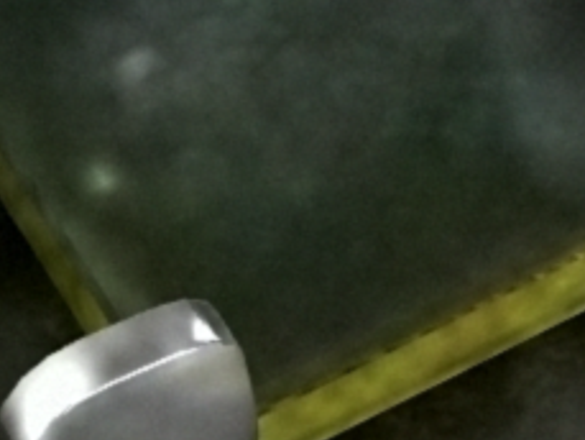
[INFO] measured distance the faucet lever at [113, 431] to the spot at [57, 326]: 13 cm.
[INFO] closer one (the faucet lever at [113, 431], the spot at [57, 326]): The faucet lever at [113, 431].
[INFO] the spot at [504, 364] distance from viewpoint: 66 cm.
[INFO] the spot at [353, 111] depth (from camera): 65 cm.
